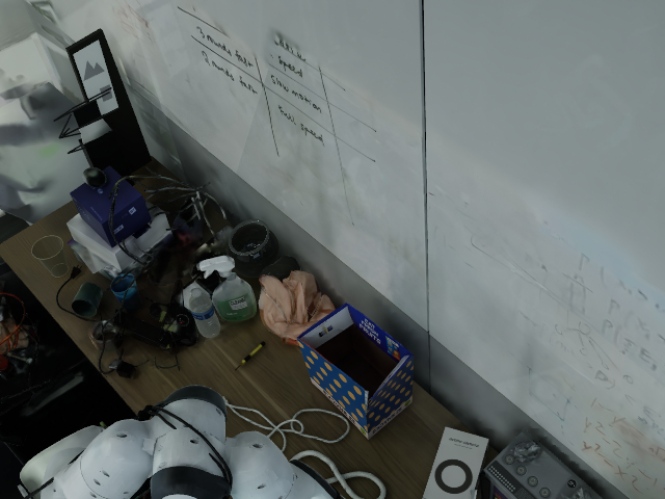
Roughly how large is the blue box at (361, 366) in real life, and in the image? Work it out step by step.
True size ≈ 32.5 cm
Edges: (317, 322), (403, 409)
Size in the image = sqrt((403 - 317)^2 + (409 - 322)^2) = 122 px
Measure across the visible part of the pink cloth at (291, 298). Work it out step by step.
True size ≈ 20.7 cm
Edges: (265, 325), (314, 276)
Size in the image = sqrt((314 - 265)^2 + (325 - 276)^2) = 69 px
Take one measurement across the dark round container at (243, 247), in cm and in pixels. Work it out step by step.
True size ≈ 15.5 cm
Edges: (233, 228), (267, 265)
Size in the image = sqrt((267 - 233)^2 + (265 - 228)^2) = 50 px
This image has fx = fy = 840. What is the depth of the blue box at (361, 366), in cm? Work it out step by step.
Distance from the camera = focal length * true size / size in the image = 840 * 32.5 / 122 = 223.8 cm
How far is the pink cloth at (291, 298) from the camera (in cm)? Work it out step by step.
Distance from the camera = focal length * true size / size in the image = 840 * 20.7 / 69 = 252.0 cm
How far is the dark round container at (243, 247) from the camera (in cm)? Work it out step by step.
Distance from the camera = focal length * true size / size in the image = 840 * 15.5 / 50 = 260.4 cm
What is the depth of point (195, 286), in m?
2.544
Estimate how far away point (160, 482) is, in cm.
127.4
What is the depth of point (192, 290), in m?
2.313
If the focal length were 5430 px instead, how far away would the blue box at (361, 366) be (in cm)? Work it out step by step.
Distance from the camera = focal length * true size / size in the image = 5430 * 32.5 / 122 = 1446.5 cm
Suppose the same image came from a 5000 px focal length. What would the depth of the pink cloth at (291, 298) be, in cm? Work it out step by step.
Distance from the camera = focal length * true size / size in the image = 5000 * 20.7 / 69 = 1500.0 cm
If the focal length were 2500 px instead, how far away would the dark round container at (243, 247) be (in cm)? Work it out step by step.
Distance from the camera = focal length * true size / size in the image = 2500 * 15.5 / 50 = 775.0 cm
